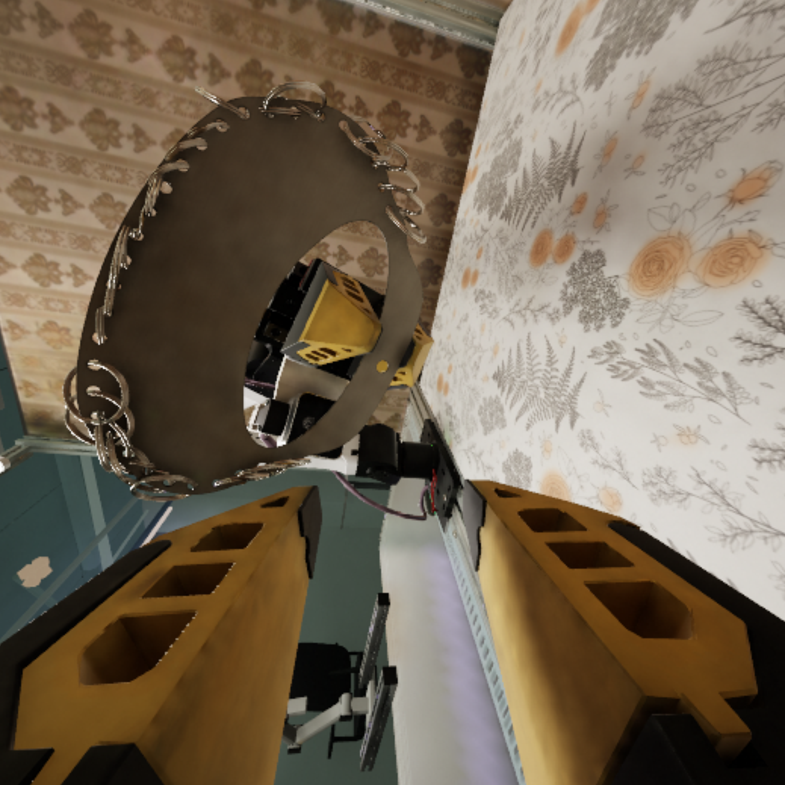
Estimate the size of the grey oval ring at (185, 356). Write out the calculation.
Physical size ~ 17.7 cm
Opposite edges: (157, 500), (350, 115)
Size in the image = sqrt((350 - 157)**2 + (500 - 115)**2) = 431 px
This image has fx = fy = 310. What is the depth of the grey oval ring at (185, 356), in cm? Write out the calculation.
Depth = focal length * physical size / size in the image = 310 * 17.7 / 431 = 12.7 cm
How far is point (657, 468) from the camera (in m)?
0.191
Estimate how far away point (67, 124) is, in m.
0.578
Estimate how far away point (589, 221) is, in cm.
27.3
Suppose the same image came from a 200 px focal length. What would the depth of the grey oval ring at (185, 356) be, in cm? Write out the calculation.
Depth = focal length * physical size / size in the image = 200 * 17.7 / 431 = 8.2 cm
